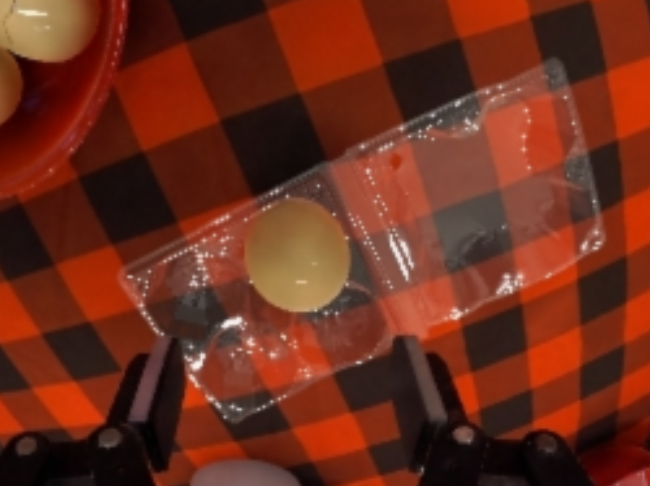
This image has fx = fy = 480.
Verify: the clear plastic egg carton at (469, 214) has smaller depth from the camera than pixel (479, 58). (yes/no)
No.
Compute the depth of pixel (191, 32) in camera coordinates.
19.5 cm.
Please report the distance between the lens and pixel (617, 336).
30.4 cm.
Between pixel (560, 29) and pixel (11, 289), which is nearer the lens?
Pixel (560, 29).
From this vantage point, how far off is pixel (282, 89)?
21.0 cm.
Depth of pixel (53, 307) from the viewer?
25.4 cm.
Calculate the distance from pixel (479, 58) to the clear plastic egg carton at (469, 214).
8.0 cm.
